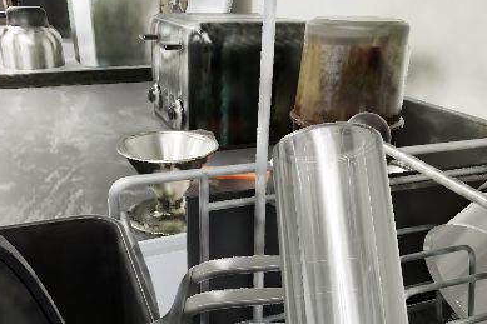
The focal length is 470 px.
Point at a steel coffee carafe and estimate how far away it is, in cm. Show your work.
Location: (25, 40)
Edges: (23, 6), (23, 70)
Apparent size = 70 − 6 = 64 px
Actual size ≈ 15.0 cm
Distance = focal length × actual size ÷ apparent size = 470 × 15.0 ÷ 64 = 110.2 cm
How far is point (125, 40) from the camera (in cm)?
123.2
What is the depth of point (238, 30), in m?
0.672
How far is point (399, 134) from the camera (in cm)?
65.0
